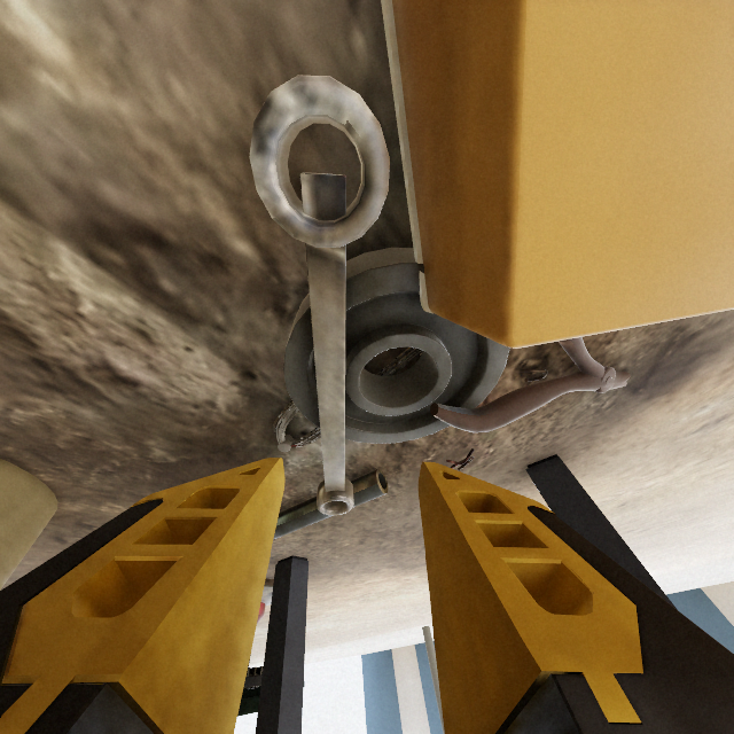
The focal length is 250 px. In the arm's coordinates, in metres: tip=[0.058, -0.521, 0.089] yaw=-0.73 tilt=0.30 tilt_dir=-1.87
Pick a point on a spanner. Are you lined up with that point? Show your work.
Spanner: pixel (325, 231)
Going straight down, the gripper lands at: (343, 361)
Error right in the image ≈ -0.006 m
Error up in the image ≈ 0.068 m
Image right, in the arm's axes = (cos(yaw), sin(yaw)) = (cos(-0.73), sin(-0.73)) = (0.745, -0.667)
Image up, in the arm's axes = (-sin(yaw), cos(yaw)) = (0.667, 0.745)
Move = error right × image right + error up × image up = -0.006 × (0.745, -0.667) + 0.068 × (0.667, 0.745) = (0.041, 0.055) m
New position = tip + move = (0.058, -0.521) + (0.041, 0.055) = (0.099, -0.466) m
Distance to move = √(0.041² + 0.055²) = 0.069 m
Lined up (within 0.02 m)? 0.069 ≥ 0.02, so no
